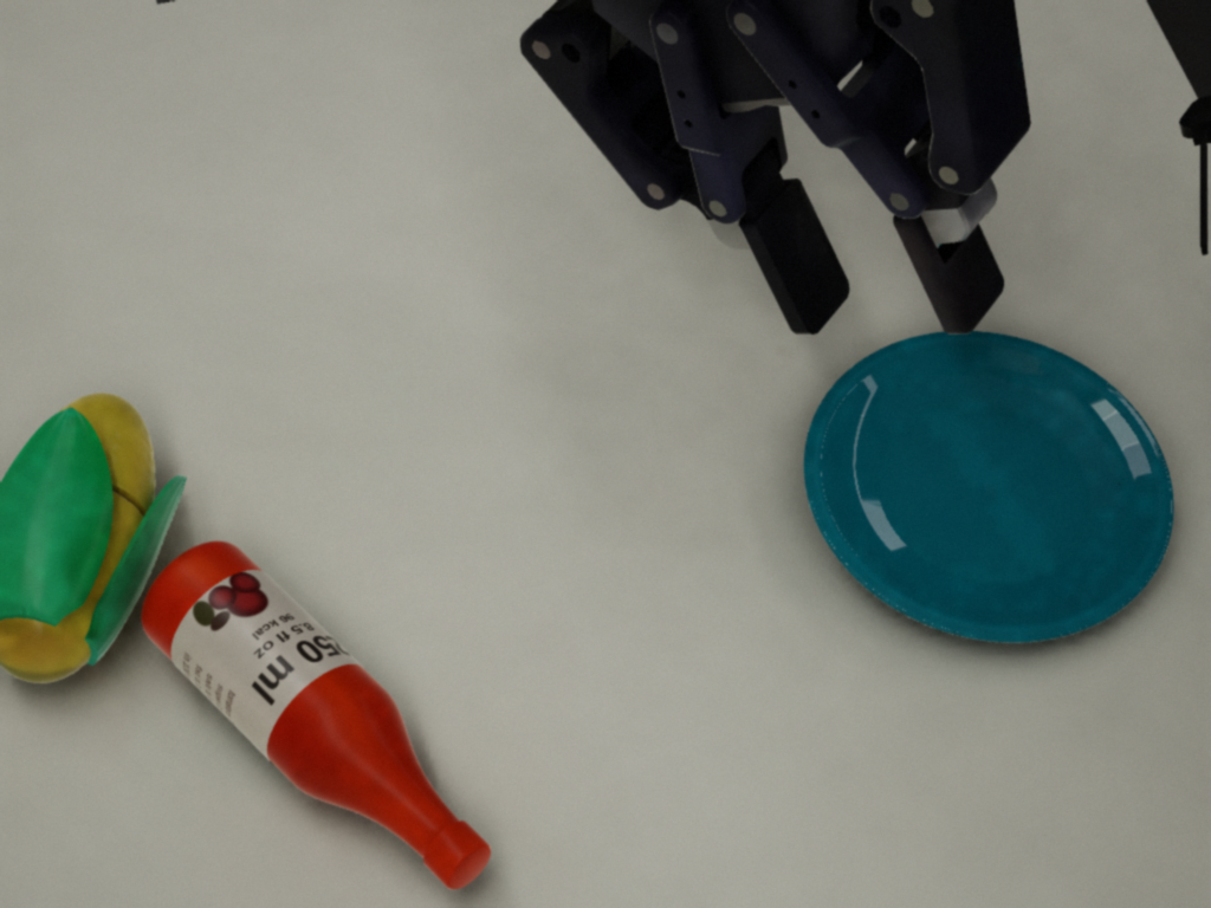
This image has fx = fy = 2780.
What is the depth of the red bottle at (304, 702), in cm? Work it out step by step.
True size ~ 11.1 cm
Edge pixels: (167, 565), (477, 874)
Apparent size = sqrt((477 - 167)**2 + (874 - 565)**2) = 438 px
Distance = focal length * true size / apparent size = 2780 * 11.1 / 438 = 70.5 cm
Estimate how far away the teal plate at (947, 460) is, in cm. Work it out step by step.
True size ~ 10.0 cm
Edge pixels: (809, 426), (1168, 546)
Apparent size = sqrt((1168 - 809)**2 + (546 - 426)**2) = 379 px
Distance = focal length * true size / apparent size = 2780 * 10.0 / 379 = 73.4 cm
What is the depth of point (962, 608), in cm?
71.9
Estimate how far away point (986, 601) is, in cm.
72.3
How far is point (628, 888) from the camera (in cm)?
67.3
